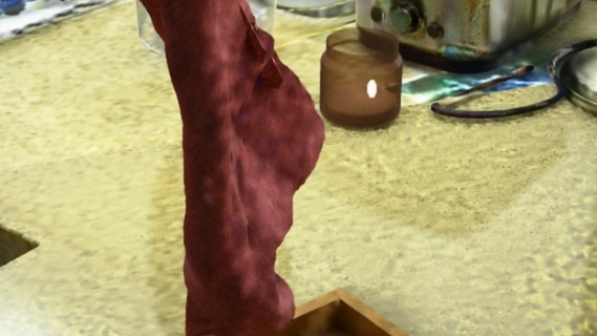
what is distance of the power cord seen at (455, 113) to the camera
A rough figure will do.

about 94 cm

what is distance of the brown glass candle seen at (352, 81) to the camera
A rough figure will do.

about 91 cm

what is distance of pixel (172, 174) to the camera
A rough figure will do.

about 86 cm

